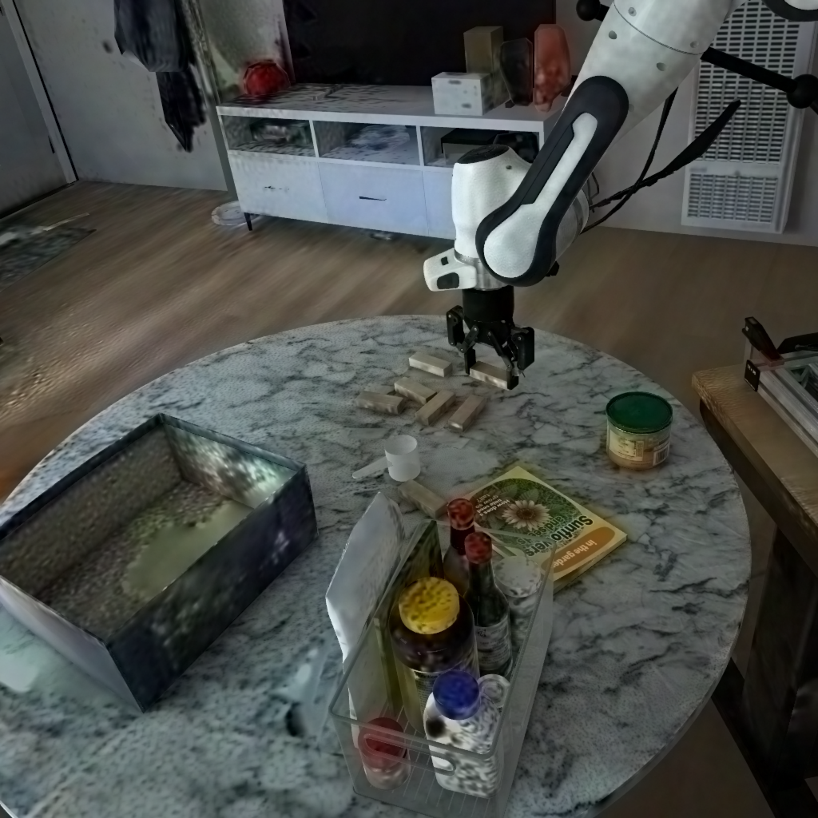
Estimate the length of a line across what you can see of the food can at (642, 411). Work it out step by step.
Actual size ~ 8.7 cm
Edges: (605, 411), (672, 411)
Apparent size = 672 - 605 = 67 px
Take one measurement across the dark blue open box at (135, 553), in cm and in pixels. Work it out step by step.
Actual size ~ 32.7 cm
Edges: (48, 643), (246, 441)
Apparent size = sqrt((246 - 48)**2 + (643 - 441)**2) = 283 px
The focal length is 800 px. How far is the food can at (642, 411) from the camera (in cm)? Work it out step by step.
Distance from the camera = focal length * actual size / apparent size = 800 * 8.7 / 67 = 103.9 cm
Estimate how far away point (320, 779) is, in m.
0.774
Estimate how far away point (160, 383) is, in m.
1.419
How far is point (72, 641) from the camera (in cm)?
85.7
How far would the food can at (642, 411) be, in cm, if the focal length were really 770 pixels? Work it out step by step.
Distance from the camera = focal length * actual size / apparent size = 770 * 8.7 / 67 = 100.0 cm
